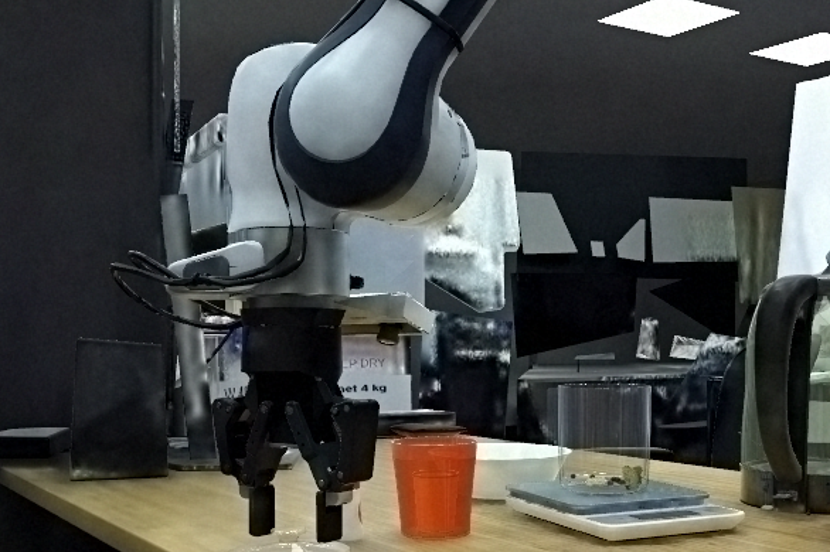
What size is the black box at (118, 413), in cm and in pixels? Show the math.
Actual size ≈ 17.1 cm
Opposite edges: (118, 341), (118, 479)
Size in the image = 479 - 341 = 138 px
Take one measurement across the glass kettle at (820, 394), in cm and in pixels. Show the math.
Actual size ≈ 23.3 cm
Opposite edges: (820, 274), (820, 514)
Size in the image = 514 - 274 = 240 px
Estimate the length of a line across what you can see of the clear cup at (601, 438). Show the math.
Actual size ≈ 8.5 cm
Opposite edges: (558, 438), (649, 438)
Size in the image = 649 - 558 = 91 px
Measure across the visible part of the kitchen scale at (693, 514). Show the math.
Actual size ≈ 21.0 cm
Opposite edges: (515, 510), (737, 510)
Size in the image = 737 - 515 = 222 px
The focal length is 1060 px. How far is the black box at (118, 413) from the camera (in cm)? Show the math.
Depth = focal length * actual size / size in the image = 1060 * 17.1 / 138 = 131.3 cm
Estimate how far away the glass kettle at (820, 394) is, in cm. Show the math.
Depth = focal length * actual size / size in the image = 1060 * 23.3 / 240 = 102.9 cm
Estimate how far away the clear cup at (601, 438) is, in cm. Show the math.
Depth = focal length * actual size / size in the image = 1060 * 8.5 / 91 = 99.0 cm
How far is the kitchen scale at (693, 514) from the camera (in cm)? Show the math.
Depth = focal length * actual size / size in the image = 1060 * 21.0 / 222 = 100.3 cm
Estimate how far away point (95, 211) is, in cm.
171.5
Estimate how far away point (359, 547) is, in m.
0.875
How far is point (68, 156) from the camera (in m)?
1.687
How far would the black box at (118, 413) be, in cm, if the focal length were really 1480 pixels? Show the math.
Depth = focal length * actual size / size in the image = 1480 * 17.1 / 138 = 183.4 cm
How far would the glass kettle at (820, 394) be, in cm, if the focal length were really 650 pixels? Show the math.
Depth = focal length * actual size / size in the image = 650 * 23.3 / 240 = 63.1 cm
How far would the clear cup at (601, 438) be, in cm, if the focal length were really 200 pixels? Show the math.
Depth = focal length * actual size / size in the image = 200 * 8.5 / 91 = 18.7 cm
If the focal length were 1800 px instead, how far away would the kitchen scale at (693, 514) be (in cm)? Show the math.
Depth = focal length * actual size / size in the image = 1800 * 21.0 / 222 = 170.3 cm
